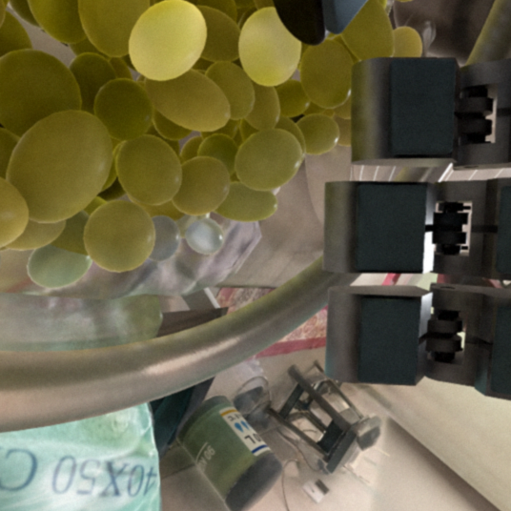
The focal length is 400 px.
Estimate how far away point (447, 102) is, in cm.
9.9
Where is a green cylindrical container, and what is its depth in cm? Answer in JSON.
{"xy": [212, 440], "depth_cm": 177.1}
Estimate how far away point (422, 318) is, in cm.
10.8
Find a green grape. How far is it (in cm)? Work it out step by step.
Pixel: (271, 43)
Edge pixels: (246, 21), (288, 78)
Size in pixels = sqrt((288 - 246)^2 + (78 - 21)^2) = 71 px
Physical size: about 2.0 cm
Distance = focal length * physical size / size in pixels = 400 * 2.0 / 71 = 11.3 cm
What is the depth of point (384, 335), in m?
0.104
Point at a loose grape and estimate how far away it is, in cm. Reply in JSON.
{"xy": [47, 164], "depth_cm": 8.7}
